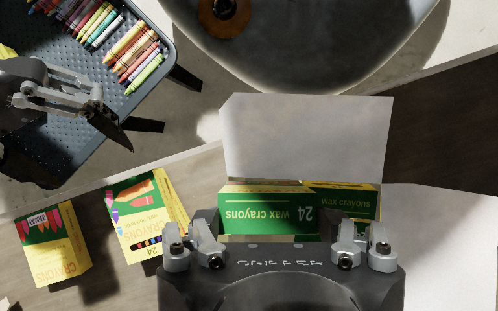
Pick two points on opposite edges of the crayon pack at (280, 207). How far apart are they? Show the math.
Actual size ≈ 6.6 cm
Edge pixels: (219, 208), (315, 207)
Size in the image = √((315 − 219)² + (208 − 207)²) = 96 px
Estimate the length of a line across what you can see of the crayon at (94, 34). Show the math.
Actual size ≈ 8.0 cm
Edge pixels: (83, 48), (117, 9)
Size in the image = √((117 − 83)² + (48 − 9)²) = 52 px
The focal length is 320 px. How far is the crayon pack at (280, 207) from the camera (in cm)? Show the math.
Distance from the camera = focal length × actual size / size in the image = 320 × 6.6 / 96 = 22.0 cm
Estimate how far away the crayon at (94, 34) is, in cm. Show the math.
Distance from the camera = focal length × actual size / size in the image = 320 × 8.0 / 52 = 49.2 cm
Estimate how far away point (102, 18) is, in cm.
49.1
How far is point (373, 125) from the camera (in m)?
0.255
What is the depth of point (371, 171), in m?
0.281
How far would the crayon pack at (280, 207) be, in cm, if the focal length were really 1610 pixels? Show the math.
Distance from the camera = focal length × actual size / size in the image = 1610 × 6.6 / 96 = 110.7 cm
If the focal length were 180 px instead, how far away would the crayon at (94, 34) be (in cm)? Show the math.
Distance from the camera = focal length × actual size / size in the image = 180 × 8.0 / 52 = 27.7 cm
